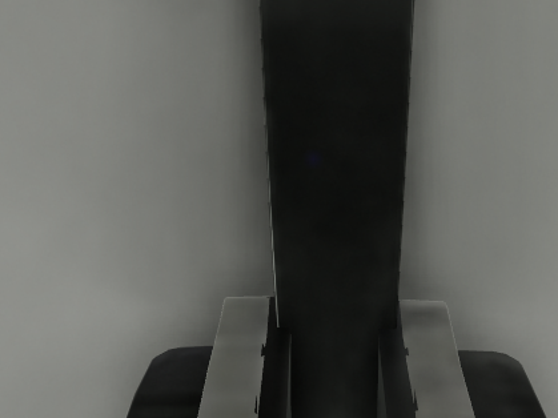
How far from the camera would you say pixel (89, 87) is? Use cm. Approximately 9.9 cm.
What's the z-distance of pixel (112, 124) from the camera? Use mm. It's roughly 101 mm from the lens.
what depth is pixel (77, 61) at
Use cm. Roughly 9.8 cm.
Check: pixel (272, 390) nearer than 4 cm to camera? Nope
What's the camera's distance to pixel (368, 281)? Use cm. I'd say 8.9 cm.
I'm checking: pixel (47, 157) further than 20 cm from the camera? Nope
